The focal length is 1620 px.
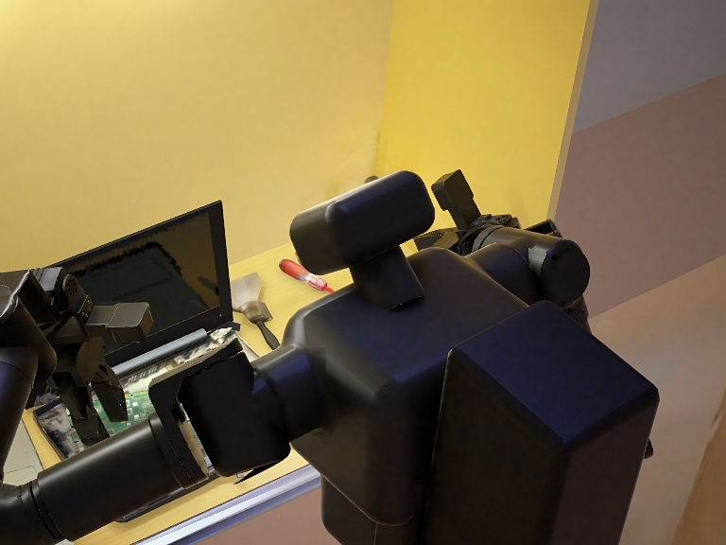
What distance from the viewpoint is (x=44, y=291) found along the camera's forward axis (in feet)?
6.538

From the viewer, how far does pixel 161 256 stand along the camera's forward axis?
234.5cm

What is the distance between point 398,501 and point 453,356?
22.1 centimetres

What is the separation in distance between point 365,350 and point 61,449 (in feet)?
2.323

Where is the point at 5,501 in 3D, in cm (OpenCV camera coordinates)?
(-38.7, 24.7, 174.8)

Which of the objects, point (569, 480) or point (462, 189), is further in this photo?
point (462, 189)

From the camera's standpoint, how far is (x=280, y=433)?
1.759 m

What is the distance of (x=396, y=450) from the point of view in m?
1.751

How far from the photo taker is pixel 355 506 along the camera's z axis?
6.315 ft

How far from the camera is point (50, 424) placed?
2.335m

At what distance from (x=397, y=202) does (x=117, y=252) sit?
60.4 centimetres

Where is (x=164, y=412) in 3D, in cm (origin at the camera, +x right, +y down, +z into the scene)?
(-21.2, 14.9, 173.2)

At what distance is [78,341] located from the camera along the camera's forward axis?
205.5 centimetres

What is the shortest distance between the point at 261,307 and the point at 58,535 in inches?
33.10

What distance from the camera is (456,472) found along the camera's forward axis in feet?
5.719

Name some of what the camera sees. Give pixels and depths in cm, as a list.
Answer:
- red screwdriver [285,263]: 261.1 cm

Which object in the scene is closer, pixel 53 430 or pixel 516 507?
pixel 516 507
